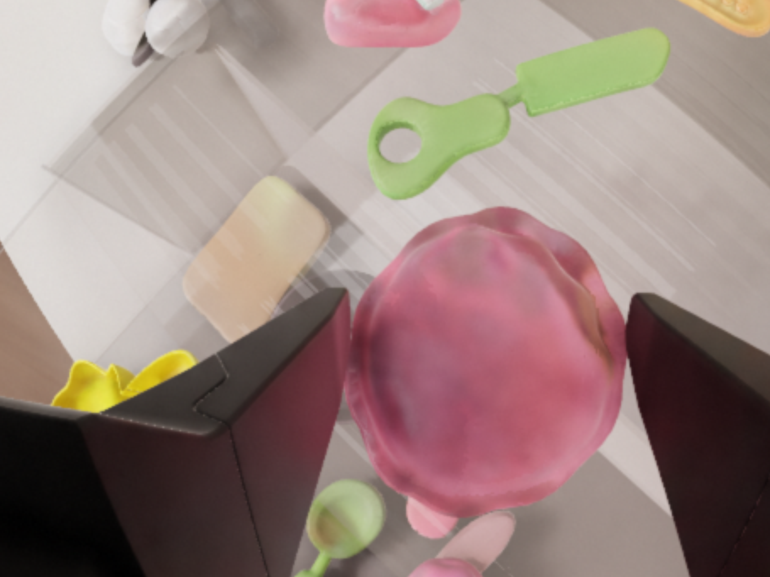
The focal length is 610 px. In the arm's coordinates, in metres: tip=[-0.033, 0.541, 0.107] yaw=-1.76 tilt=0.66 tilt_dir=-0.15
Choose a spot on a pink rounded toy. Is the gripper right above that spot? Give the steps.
Pink rounded toy: at (408, 22)
Spot straight below the gripper: (479, 339)
Gap right in the image ≈ -0.020 m
Gap up in the image ≈ 0.089 m
Image right, in the arm's axes = (cos(yaw), sin(yaw)) = (cos(-1.76), sin(-1.76)) = (-0.188, -0.982)
Image up, in the arm's axes = (-sin(yaw), cos(yaw)) = (0.982, -0.188)
Move = gap right × image right + gap up × image up = -0.020 × (-0.188, -0.982) + 0.089 × (0.982, -0.188) = (0.091, 0.003) m
Target = tip + move = (-0.033, 0.541) + (0.091, 0.003) = (0.058, 0.544) m
Distance to move = √(0.091² + 0.003²) = 0.091 m
Lined up (within 0.02 m)? 0.091 ≥ 0.02, so no
